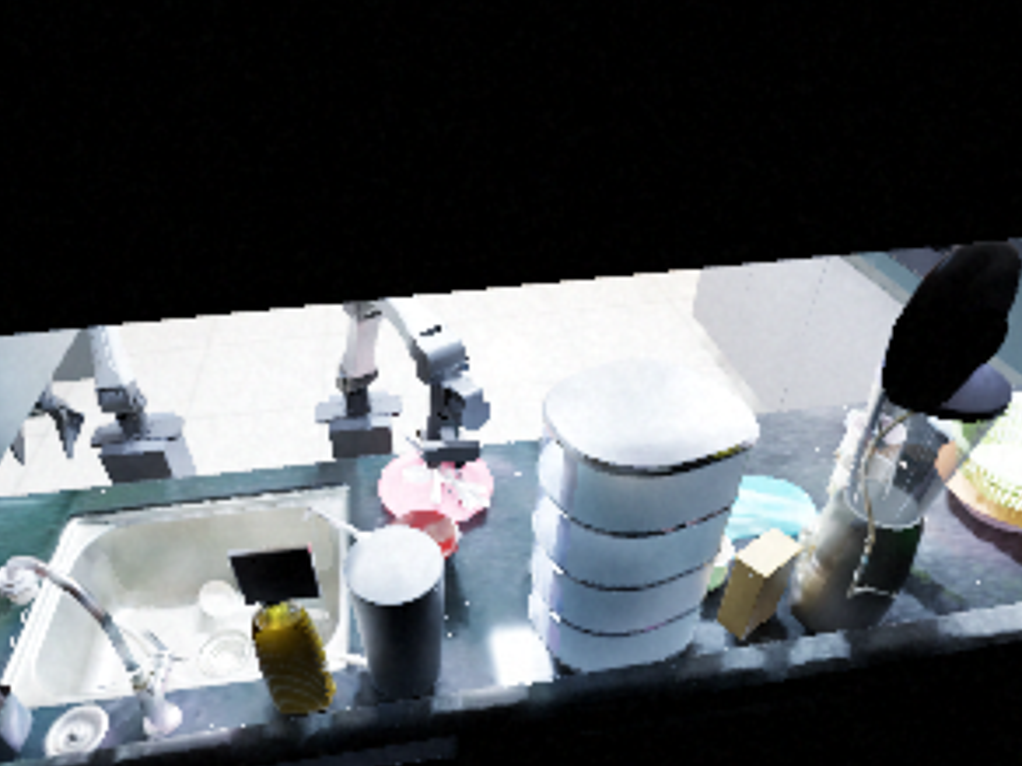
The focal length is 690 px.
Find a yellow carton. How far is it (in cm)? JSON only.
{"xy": [736, 617], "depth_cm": 104.8}
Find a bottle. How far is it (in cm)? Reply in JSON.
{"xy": [281, 627], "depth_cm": 87.7}
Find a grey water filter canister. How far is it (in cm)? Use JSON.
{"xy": [418, 631], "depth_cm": 90.9}
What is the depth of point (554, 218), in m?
0.484
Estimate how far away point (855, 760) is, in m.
1.196
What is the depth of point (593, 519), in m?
0.827
